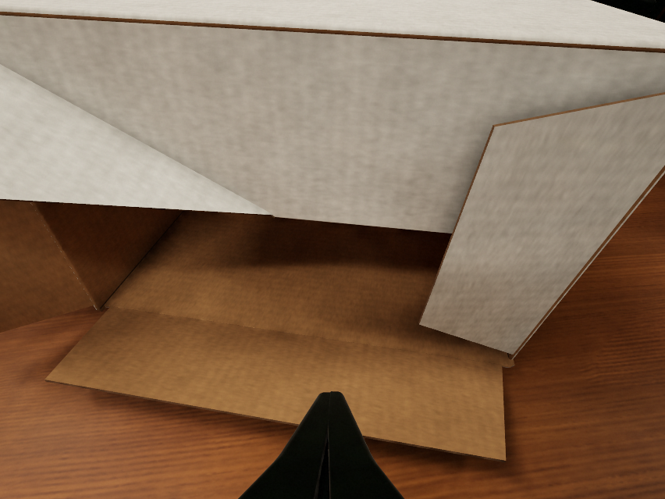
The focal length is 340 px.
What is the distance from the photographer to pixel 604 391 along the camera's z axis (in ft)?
0.550

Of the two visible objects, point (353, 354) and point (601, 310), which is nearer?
point (353, 354)

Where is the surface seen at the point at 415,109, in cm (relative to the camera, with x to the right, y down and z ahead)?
(2.6, -4.1, 11.2)

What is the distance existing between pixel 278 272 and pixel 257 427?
0.343 ft

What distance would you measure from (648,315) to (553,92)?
0.193m

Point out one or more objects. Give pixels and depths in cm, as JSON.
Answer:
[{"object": "carton", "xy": [211, 96], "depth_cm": 11.9}]

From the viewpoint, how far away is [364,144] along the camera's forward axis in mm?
120

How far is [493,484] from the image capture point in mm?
134

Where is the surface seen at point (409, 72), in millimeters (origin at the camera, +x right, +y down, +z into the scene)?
(23, -50, 107)

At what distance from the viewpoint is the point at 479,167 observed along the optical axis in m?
0.105

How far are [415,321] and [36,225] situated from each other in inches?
7.88

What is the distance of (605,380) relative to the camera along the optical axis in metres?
0.173

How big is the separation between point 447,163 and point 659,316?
0.665 ft

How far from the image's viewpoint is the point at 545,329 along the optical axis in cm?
20.1

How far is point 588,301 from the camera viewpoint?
218 mm

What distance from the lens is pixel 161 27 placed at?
0.111m

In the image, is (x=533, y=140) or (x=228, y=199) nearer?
(x=533, y=140)
